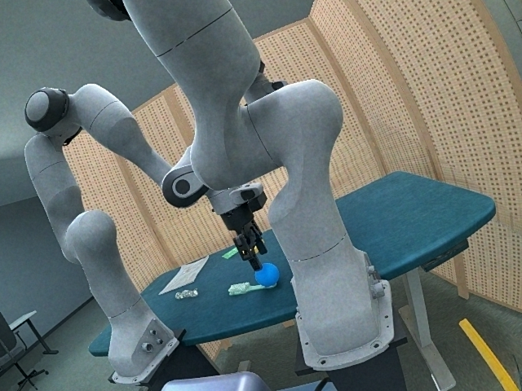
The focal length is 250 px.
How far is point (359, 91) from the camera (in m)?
1.193
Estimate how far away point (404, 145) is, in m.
1.030
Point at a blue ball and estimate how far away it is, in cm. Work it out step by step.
Location: (271, 277)
Opposite edges: (259, 283), (275, 266)
Apparent size = √((275 − 259)² + (283 − 266)²) = 23 px
Physical size ≈ 6.1 cm
Distance = focal length × physical size ÷ apparent size = 250 × 6.1 ÷ 23 = 66.3 cm
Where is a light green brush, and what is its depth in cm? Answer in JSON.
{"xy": [241, 287], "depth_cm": 68.5}
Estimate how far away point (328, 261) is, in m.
0.357
